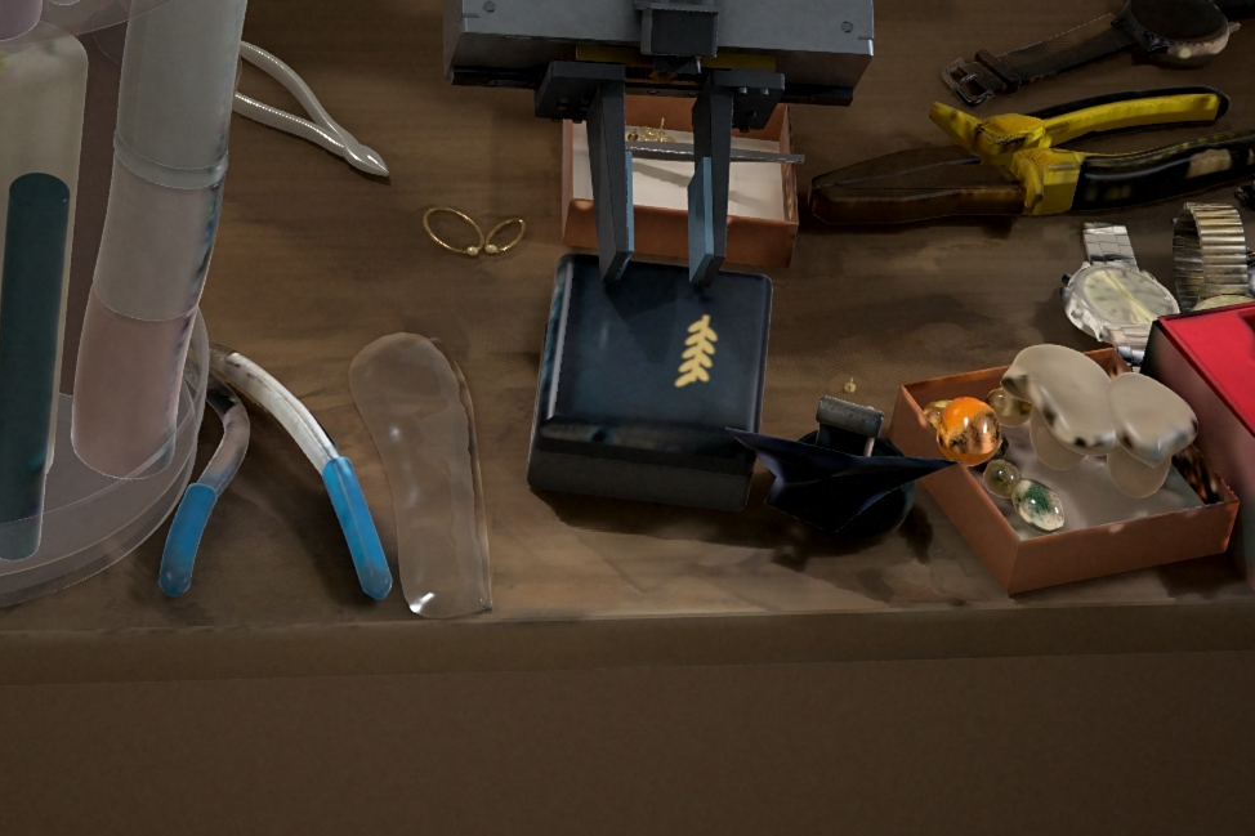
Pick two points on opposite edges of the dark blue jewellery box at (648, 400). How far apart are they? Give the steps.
Actual size ≈ 9.1 cm
Endpoints: (637, 499), (665, 262)
Apparent size = √((665 − 637)² + (499 − 262)²) = 239 px
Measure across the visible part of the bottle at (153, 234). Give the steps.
Actual size ≈ 3.8 cm
Endpoints: (104, 227), (213, 244)
Apparent size = √((213 − 104)² + (244 − 227)²) = 110 px
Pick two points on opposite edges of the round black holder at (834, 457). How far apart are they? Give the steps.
Actual size ≈ 4.8 cm
Endpoints: (795, 518), (867, 406)
Apparent size = √((867 − 795)² + (518 − 406)²) = 133 px
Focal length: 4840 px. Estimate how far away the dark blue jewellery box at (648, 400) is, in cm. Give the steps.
Distance from the camera = focal length × actual size ÷ apparent size = 4840 × 9.1 ÷ 239 = 184.3 cm
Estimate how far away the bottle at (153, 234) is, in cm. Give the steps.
Distance from the camera = focal length × actual size ÷ apparent size = 4840 × 3.8 ÷ 110 = 167.2 cm
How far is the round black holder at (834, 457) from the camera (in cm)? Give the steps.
Distance from the camera = focal length × actual size ÷ apparent size = 4840 × 4.8 ÷ 133 = 174.7 cm
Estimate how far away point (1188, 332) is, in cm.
177.8
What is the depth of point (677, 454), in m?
1.72
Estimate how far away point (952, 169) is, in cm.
190.0
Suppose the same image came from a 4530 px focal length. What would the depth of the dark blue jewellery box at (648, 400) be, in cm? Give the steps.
Distance from the camera = focal length × actual size ÷ apparent size = 4530 × 9.1 ÷ 239 = 172.5 cm
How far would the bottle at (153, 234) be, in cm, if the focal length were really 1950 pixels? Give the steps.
Distance from the camera = focal length × actual size ÷ apparent size = 1950 × 3.8 ÷ 110 = 67.4 cm
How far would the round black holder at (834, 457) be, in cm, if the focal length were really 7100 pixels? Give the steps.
Distance from the camera = focal length × actual size ÷ apparent size = 7100 × 4.8 ÷ 133 = 256.2 cm
